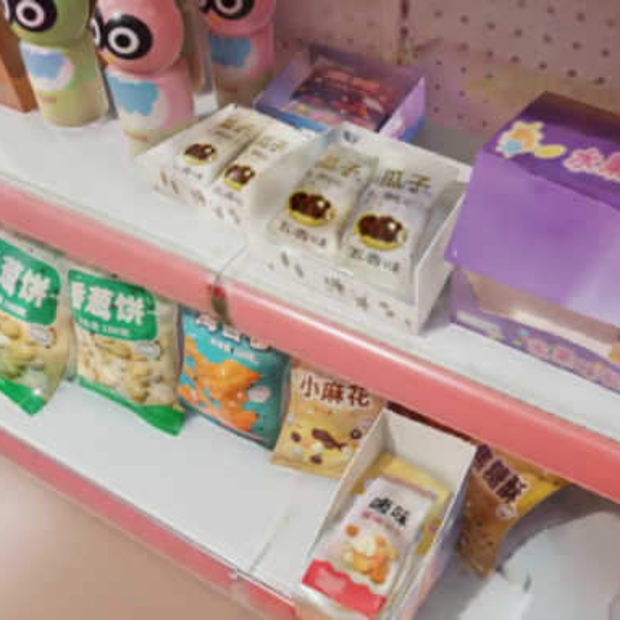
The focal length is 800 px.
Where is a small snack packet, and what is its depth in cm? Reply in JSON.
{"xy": [399, 504], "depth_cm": 80.7}
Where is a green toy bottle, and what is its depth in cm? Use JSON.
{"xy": [62, 92], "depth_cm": 74.3}
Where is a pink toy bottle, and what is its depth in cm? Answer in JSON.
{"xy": [144, 86], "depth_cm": 67.0}
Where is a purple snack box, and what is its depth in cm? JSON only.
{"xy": [606, 213], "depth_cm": 50.3}
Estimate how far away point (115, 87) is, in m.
0.678
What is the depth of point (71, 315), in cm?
101.2
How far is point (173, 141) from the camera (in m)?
0.707
